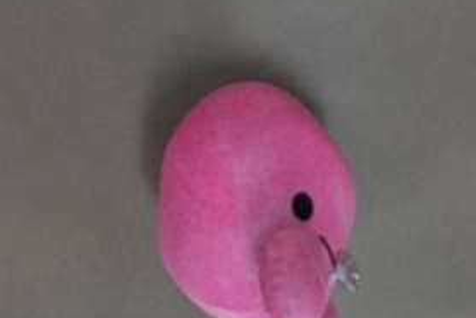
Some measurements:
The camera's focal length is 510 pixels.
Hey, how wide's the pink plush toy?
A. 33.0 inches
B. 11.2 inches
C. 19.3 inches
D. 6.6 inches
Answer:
D.
